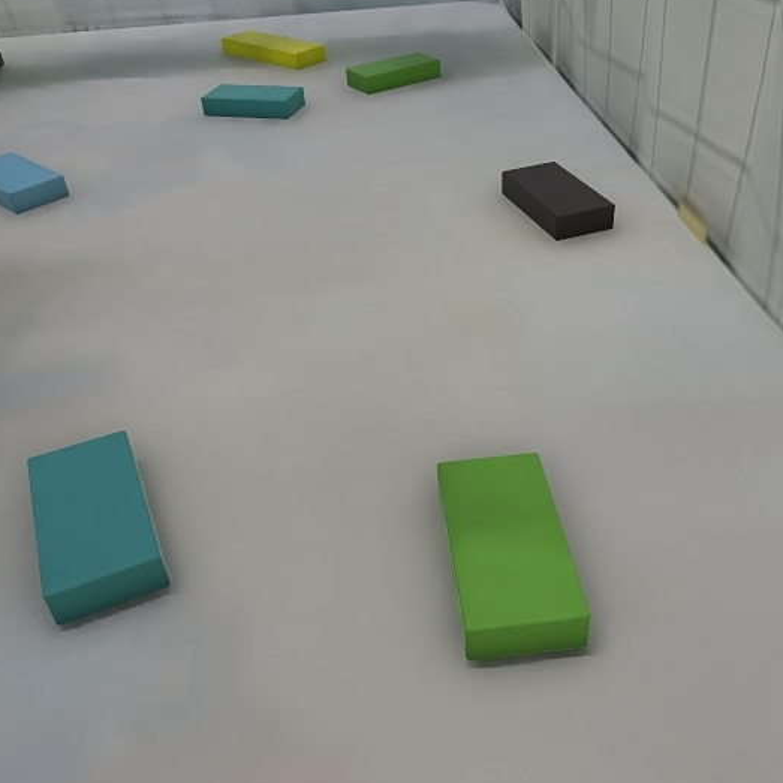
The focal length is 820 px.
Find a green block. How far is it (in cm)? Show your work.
Position in the image: (487, 518)
Opposite edges: (450, 565), (568, 545)
Size in pixels = √((568 - 450)² + (565 - 545)²) = 120 px
Physical size ≈ 3.2 cm
Distance = focal length × physical size / size in pixels = 820 × 3.2 / 120 = 21.9 cm
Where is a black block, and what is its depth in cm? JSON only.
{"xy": [554, 211], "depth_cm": 38.2}
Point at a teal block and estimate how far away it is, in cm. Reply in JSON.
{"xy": [69, 496], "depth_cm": 24.3}
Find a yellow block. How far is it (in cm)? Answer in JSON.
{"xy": [268, 51], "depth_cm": 65.3}
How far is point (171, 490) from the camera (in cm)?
26.2
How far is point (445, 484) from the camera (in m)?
0.239
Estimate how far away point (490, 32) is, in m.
0.706
